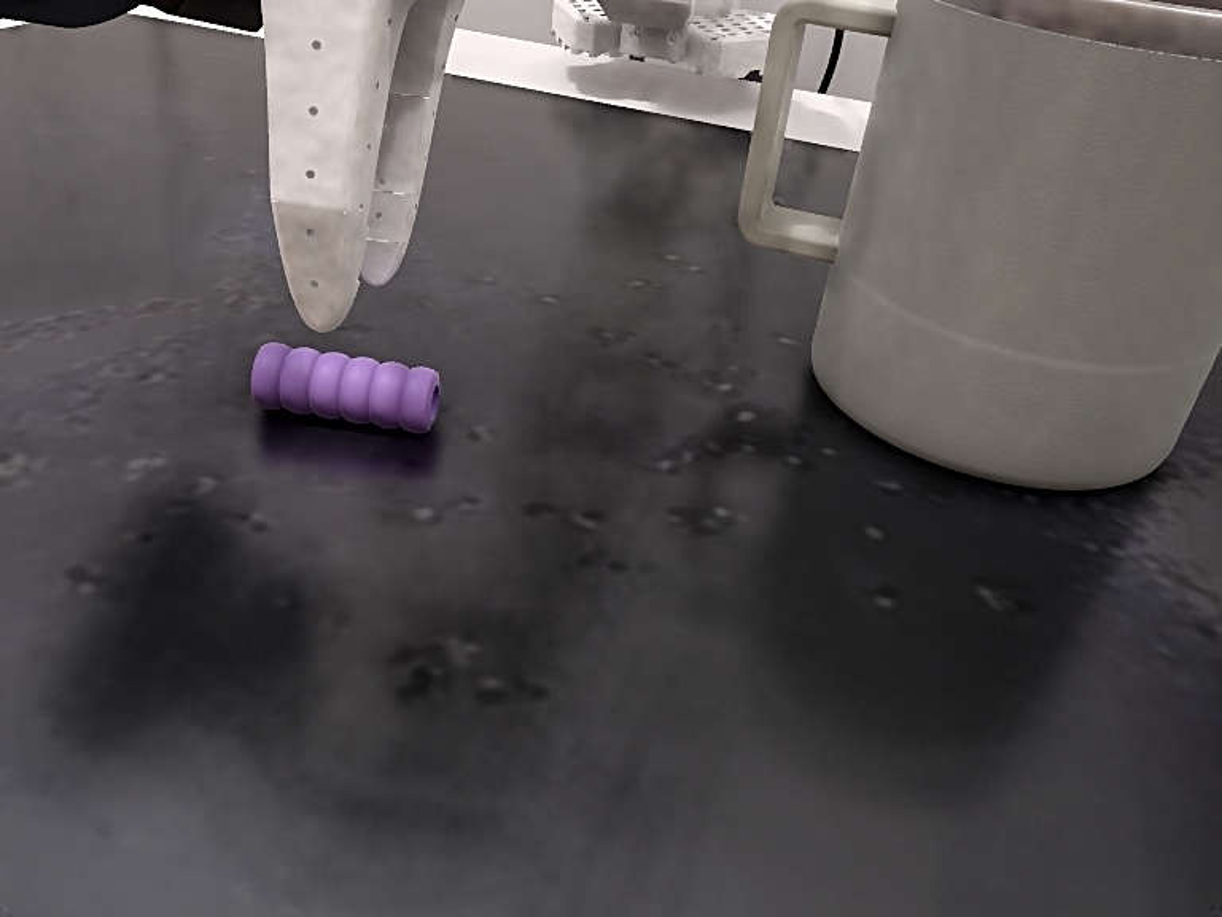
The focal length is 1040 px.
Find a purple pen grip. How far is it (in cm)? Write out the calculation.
Pixel: (277, 378)
Edges: (251, 372), (438, 403)
Span in the image = √((438 - 251)² + (403 - 372)²) = 190 px
Physical span ≈ 3.9 cm
Depth = focal length · physical span / span in the image = 1040 · 3.9 / 190 = 21.3 cm
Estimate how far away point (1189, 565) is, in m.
0.211
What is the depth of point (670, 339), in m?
0.271
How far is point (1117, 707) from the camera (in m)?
0.175
